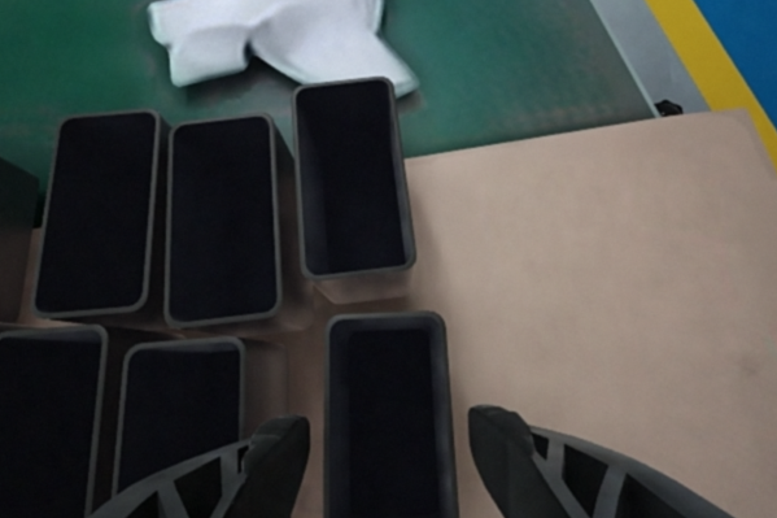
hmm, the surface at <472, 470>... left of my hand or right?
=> right
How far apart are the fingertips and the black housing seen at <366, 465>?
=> 4.9cm
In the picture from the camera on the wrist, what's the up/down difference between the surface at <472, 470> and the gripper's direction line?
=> down: 2.9cm
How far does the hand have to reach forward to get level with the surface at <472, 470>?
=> 4.2cm
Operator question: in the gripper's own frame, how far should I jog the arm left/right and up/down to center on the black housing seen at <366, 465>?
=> left: 0.7cm, down: 2.7cm
